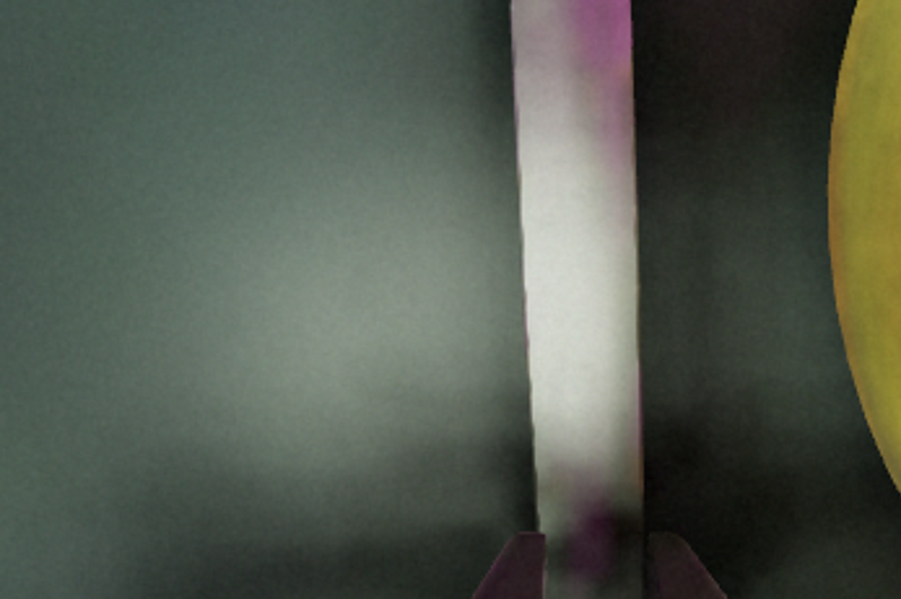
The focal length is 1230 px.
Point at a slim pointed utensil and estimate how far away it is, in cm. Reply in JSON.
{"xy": [590, 138], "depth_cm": 11.4}
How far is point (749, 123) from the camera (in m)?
0.118
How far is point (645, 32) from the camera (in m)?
0.118
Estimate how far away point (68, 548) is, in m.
0.118
